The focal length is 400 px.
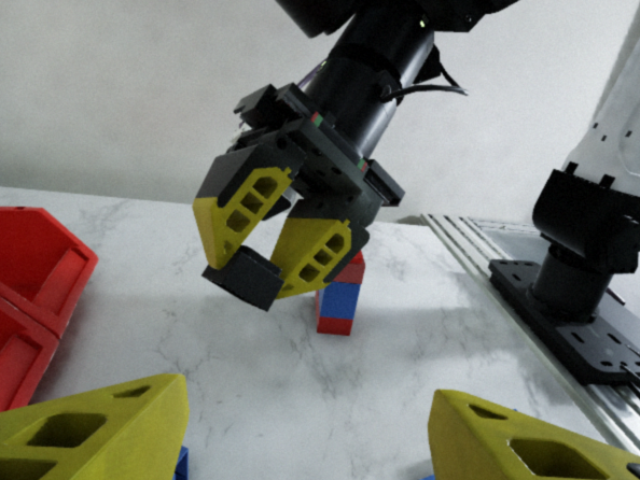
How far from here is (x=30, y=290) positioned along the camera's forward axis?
0.37 meters

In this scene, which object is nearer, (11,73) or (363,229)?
(363,229)

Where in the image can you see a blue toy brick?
(336, 301)

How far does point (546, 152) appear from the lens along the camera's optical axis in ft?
2.32

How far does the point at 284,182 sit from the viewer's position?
0.20 m

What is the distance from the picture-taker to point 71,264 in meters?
0.35

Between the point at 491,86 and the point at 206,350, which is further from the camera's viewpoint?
the point at 491,86

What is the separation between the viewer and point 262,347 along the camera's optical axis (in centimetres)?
34.9

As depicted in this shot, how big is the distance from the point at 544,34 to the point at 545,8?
3.7 centimetres

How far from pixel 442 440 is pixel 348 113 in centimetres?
18.2

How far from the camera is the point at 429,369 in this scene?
35.3cm

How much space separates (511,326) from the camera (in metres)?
0.45

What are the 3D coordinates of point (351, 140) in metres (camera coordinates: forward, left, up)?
(0.225, -0.018, 0.056)

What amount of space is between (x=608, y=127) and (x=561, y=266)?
0.14m

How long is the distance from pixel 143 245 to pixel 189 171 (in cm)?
21.4

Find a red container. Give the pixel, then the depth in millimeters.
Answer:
[9,253], 357 millimeters

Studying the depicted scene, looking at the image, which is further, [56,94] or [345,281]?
[56,94]

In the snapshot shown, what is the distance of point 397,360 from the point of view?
1.176 feet

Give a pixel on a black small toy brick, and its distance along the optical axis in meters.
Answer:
(253, 287), 0.210 meters

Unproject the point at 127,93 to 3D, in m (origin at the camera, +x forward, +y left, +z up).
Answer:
(0.592, 0.286, 0.219)
